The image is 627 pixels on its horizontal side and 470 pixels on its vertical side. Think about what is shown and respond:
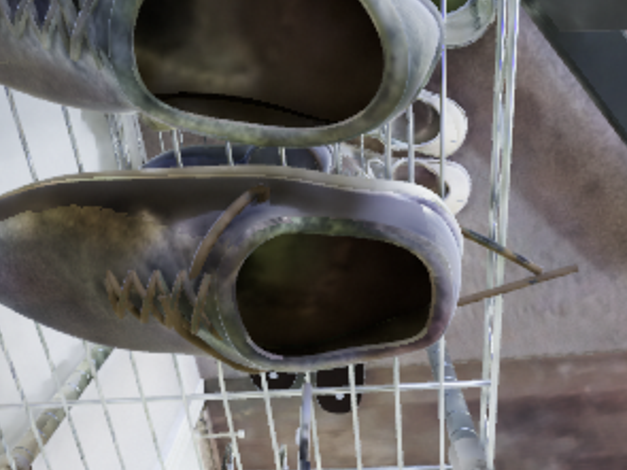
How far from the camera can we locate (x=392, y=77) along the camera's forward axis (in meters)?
0.20

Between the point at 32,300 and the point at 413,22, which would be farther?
the point at 32,300

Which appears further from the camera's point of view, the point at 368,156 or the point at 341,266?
the point at 368,156

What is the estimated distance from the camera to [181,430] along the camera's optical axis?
2.970ft

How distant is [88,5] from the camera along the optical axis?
0.21 meters

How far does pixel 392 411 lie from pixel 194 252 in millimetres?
909

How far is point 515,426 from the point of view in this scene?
41.63 inches

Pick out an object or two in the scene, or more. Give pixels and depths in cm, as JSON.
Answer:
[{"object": "brown shoe", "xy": [241, 288], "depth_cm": 31.1}]

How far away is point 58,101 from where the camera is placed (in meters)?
0.25

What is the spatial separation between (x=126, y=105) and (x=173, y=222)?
0.06 m

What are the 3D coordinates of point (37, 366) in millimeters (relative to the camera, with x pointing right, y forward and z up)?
(-293, 557, -140)

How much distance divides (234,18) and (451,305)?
0.539 feet

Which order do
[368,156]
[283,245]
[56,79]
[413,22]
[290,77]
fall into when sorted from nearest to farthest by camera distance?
[413,22] → [56,79] → [290,77] → [283,245] → [368,156]

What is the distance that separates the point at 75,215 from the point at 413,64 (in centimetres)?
17.7

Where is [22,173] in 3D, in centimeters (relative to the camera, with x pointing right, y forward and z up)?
(-31.1, 58.4, 6.4)

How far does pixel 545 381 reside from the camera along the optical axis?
40.30 inches

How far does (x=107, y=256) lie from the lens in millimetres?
261

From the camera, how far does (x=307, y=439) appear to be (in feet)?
0.63
